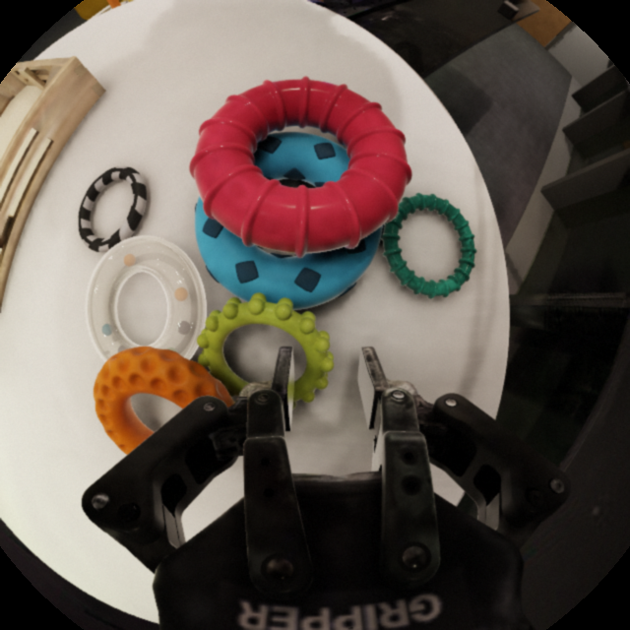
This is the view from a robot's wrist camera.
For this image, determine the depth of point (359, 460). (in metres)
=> 0.155 m
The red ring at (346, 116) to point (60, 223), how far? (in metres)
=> 0.214 m
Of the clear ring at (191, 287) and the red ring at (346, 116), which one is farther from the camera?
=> the clear ring
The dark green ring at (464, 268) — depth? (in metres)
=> 0.142 m
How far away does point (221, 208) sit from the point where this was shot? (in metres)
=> 0.087 m
